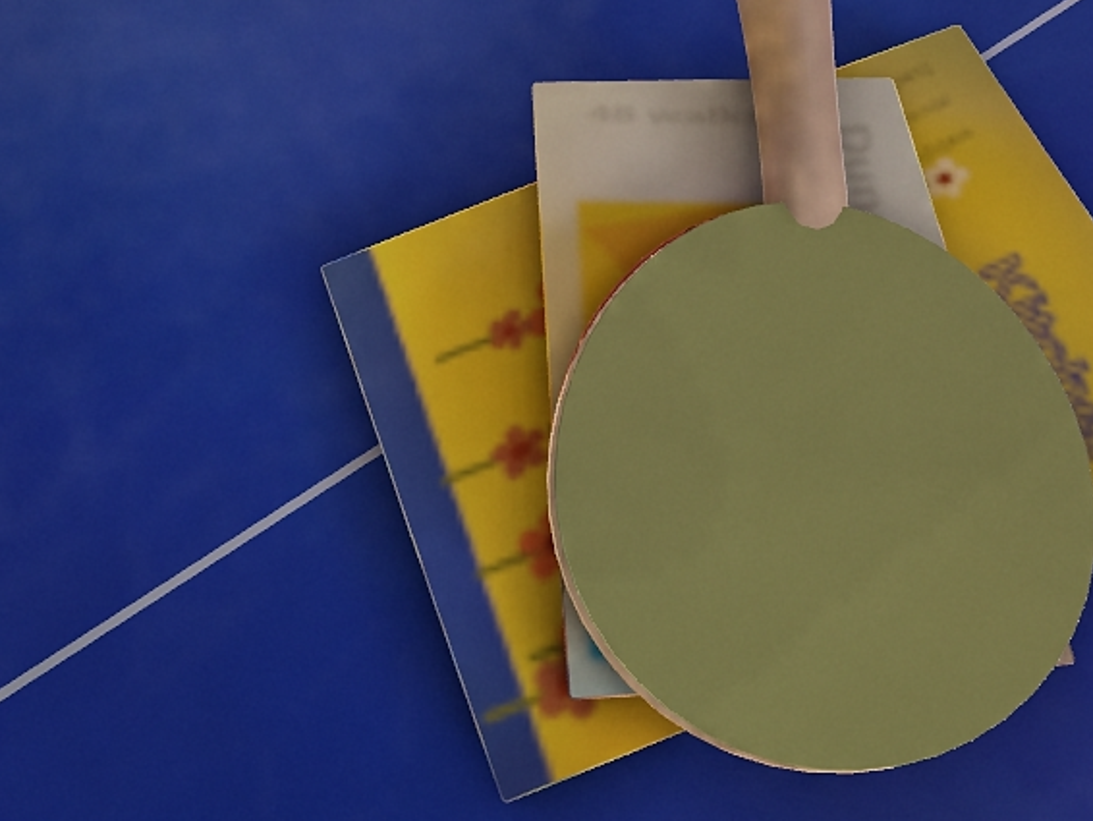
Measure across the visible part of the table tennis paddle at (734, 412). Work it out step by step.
Real size ~ 14.5 cm
Endpoints: (548, 513), (980, 280)
Size in the image = sqrt((980 - 548)**2 + (513 - 280)**2) = 491 px
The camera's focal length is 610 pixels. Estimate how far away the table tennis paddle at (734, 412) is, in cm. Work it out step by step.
Distance from the camera = focal length * real size / size in the image = 610 * 14.5 / 491 = 18.0 cm
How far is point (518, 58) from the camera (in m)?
0.262
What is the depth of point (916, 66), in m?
0.236
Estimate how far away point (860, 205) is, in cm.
20.6
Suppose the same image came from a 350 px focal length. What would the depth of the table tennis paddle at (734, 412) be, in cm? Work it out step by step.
Distance from the camera = focal length * real size / size in the image = 350 * 14.5 / 491 = 10.3 cm
